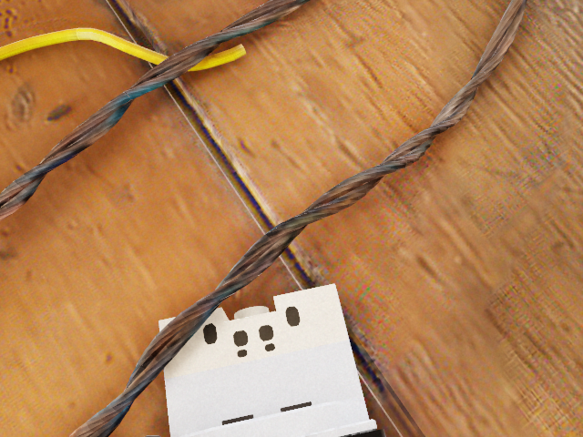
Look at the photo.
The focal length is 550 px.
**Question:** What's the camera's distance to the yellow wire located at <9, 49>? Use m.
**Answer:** Roughly 0.143 meters

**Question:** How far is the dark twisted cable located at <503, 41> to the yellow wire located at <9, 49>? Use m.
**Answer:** Roughly 0.128 meters

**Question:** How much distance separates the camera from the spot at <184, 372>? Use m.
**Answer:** Roughly 0.107 meters

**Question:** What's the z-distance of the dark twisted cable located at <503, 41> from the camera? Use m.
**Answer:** Roughly 0.140 meters

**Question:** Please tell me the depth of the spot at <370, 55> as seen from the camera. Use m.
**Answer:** Roughly 0.145 meters

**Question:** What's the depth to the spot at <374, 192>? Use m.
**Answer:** Roughly 0.134 meters

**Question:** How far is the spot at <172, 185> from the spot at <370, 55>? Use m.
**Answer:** Roughly 0.062 meters

